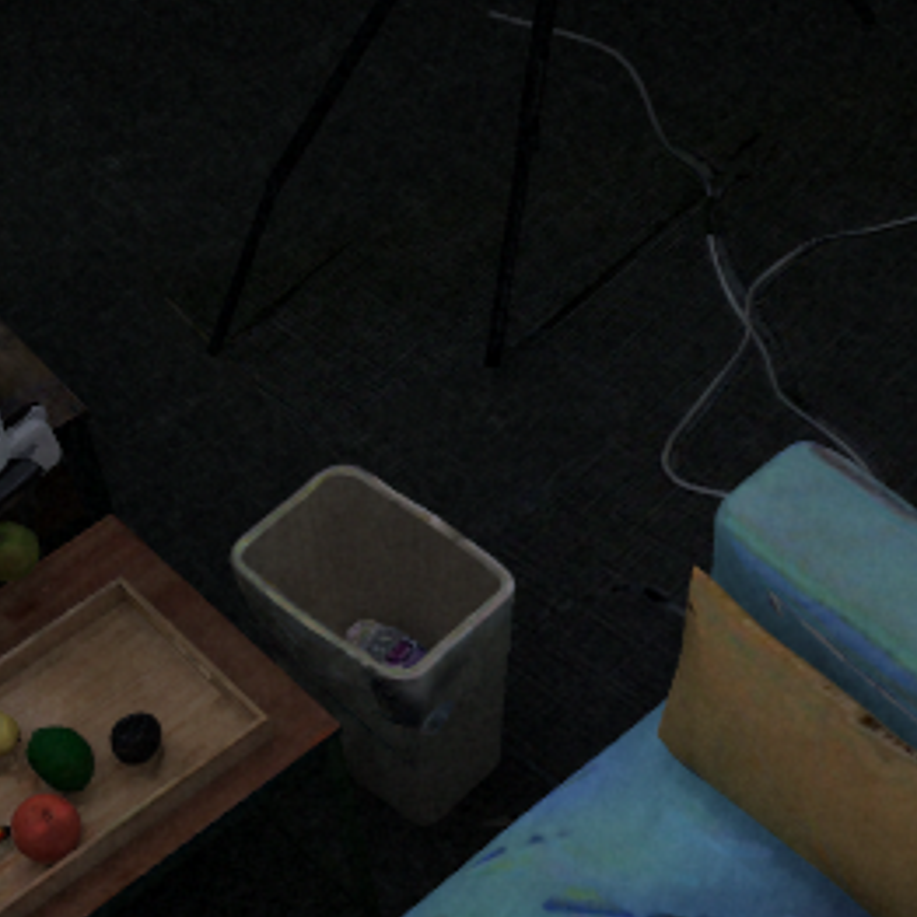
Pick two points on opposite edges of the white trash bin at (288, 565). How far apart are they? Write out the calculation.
Actual size ≈ 44.0 cm
Edge pixels: (269, 514), (500, 745)
Apparent size = √((500 - 269)² + (745 - 514)²) = 327 px
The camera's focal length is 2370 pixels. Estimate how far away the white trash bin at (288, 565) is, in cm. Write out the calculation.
Distance = focal length × actual size / apparent size = 2370 × 44.0 / 327 = 318.9 cm
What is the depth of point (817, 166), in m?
3.94
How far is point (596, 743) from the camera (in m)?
3.24
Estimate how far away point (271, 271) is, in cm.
386.9
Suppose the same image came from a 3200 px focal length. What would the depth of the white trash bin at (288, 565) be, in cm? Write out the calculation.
Distance = focal length × actual size / apparent size = 3200 × 44.0 / 327 = 430.6 cm
